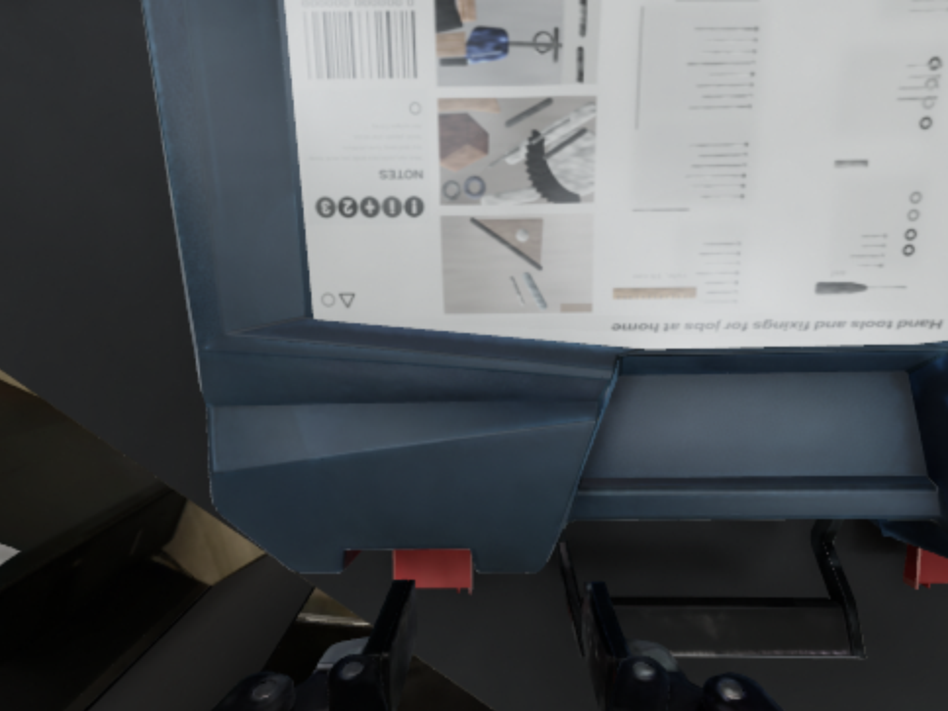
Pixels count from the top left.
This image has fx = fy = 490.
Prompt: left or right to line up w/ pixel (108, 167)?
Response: left

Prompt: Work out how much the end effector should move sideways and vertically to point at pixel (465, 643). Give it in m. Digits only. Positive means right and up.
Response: [-0.019, -0.087]

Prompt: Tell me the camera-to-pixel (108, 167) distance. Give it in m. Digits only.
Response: 0.226

